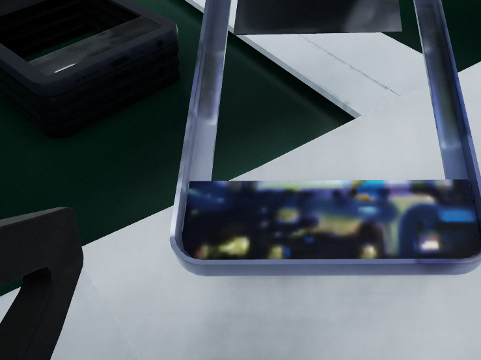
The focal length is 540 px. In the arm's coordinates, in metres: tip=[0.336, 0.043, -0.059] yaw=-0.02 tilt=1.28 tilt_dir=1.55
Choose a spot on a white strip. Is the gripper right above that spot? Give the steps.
White strip: pixel (276, 48)
Where the gripper would land: (308, 261)
Gap right in the image ≈ -0.016 m
Gap up in the image ≈ 0.187 m
Image right, in the arm's axes = (cos(yaw), sin(yaw)) = (cos(-0.02), sin(-0.02)) = (1.000, -0.020)
Image up, in the arm's axes = (-sin(yaw), cos(yaw)) = (0.020, 1.000)
Move = gap right × image right + gap up × image up = -0.016 × (1.000, -0.020) + 0.187 × (0.020, 1.000) = (-0.012, 0.187) m
Target = tip + move = (0.336, 0.043) + (-0.012, 0.187) = (0.324, 0.230) m
Length of the move = √((-0.012)² + 0.187²) = 0.187 m
Lined up (within 0.02 m)? 0.187 ≥ 0.02, so no
